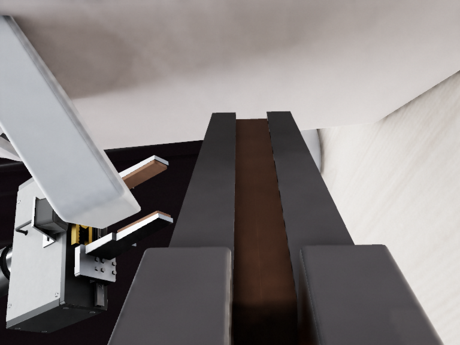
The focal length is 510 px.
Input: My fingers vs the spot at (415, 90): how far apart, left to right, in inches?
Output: 1.9 in to the right
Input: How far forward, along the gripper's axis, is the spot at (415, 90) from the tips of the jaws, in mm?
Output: 70 mm
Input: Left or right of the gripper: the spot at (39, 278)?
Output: left
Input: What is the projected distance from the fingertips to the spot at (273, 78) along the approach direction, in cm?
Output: 4.2 cm
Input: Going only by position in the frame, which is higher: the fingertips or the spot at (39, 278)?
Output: the fingertips
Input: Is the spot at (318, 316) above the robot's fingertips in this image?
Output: no
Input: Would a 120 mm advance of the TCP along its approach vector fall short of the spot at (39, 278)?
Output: yes
